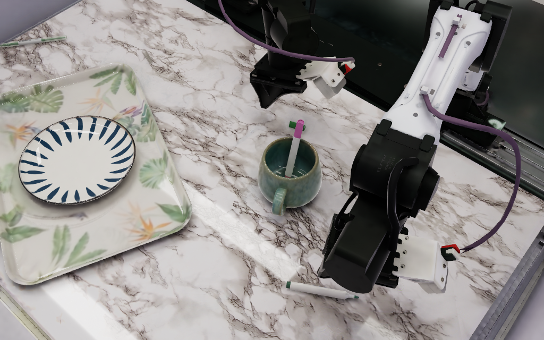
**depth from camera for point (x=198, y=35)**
1243 millimetres or so.

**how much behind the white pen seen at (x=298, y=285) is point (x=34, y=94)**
Something like 268 millimetres.

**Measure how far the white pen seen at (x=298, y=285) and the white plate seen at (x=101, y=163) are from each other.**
~426 millimetres

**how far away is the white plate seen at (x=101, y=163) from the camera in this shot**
I'd say 1005 millimetres.

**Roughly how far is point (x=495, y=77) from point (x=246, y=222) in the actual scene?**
620 millimetres

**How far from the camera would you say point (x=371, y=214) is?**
It's roughly 599 millimetres from the lens.

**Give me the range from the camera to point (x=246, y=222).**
Point (x=246, y=222) sits about 941 millimetres away.

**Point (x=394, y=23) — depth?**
1263 millimetres, roughly.

